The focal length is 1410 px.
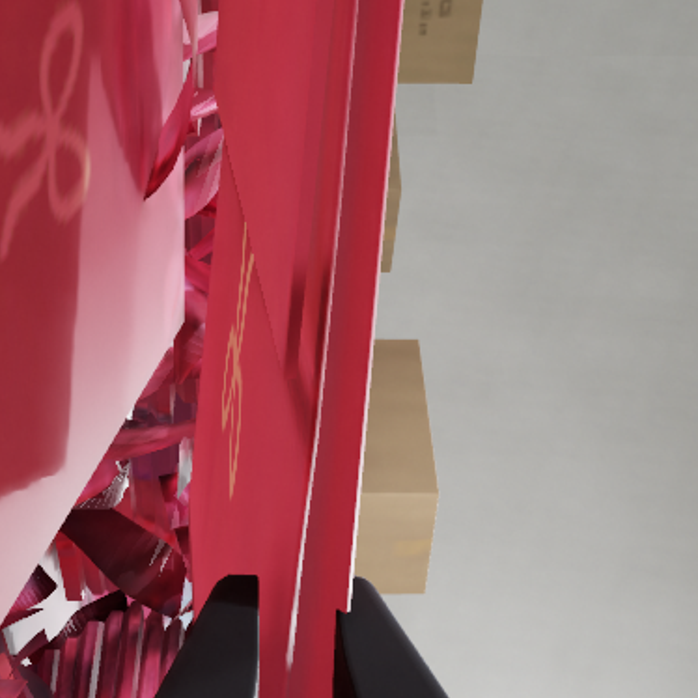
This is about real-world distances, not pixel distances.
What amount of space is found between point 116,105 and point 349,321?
13.0 centimetres

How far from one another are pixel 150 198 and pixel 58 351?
0.145ft

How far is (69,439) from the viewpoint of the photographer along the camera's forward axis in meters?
0.228

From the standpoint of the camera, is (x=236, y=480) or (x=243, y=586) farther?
(x=236, y=480)

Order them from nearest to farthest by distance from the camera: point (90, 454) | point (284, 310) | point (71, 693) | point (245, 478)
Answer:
point (284, 310)
point (245, 478)
point (90, 454)
point (71, 693)

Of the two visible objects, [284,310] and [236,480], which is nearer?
[284,310]

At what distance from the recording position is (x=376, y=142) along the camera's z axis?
0.097 m

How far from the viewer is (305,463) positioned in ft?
0.337

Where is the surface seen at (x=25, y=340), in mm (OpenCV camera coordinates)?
(-47, -1, 201)

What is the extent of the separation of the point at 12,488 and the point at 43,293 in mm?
29

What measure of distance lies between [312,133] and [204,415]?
13.4 centimetres

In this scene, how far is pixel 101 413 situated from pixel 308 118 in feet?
0.513

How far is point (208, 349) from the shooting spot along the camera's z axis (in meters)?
0.228

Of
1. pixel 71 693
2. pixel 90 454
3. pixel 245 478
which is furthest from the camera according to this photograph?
pixel 71 693

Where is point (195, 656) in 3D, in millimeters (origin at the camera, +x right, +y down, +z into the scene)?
(-11, 22, 98)

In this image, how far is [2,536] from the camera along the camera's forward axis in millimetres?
206

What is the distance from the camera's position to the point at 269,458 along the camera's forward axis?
12.6cm

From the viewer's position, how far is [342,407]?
10.6 cm

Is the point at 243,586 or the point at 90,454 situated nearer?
the point at 243,586

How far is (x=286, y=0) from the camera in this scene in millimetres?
112

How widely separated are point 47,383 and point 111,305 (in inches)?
1.10

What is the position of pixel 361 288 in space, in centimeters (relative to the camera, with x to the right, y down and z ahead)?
(0.1, -0.4, 10.1)

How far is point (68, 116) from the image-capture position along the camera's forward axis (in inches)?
8.00
